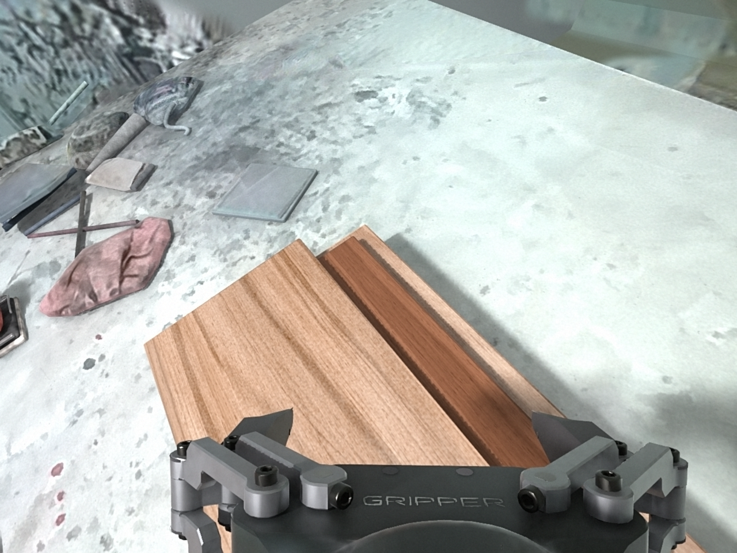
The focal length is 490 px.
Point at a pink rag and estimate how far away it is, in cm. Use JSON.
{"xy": [106, 266], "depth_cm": 65.6}
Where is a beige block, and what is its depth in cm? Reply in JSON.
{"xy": [123, 171], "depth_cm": 84.6}
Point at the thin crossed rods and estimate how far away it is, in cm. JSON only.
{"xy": [131, 222], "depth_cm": 75.2}
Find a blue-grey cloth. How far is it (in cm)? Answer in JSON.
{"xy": [173, 91], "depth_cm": 96.0}
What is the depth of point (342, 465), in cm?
13.4
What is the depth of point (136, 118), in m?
0.95
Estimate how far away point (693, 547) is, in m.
0.28
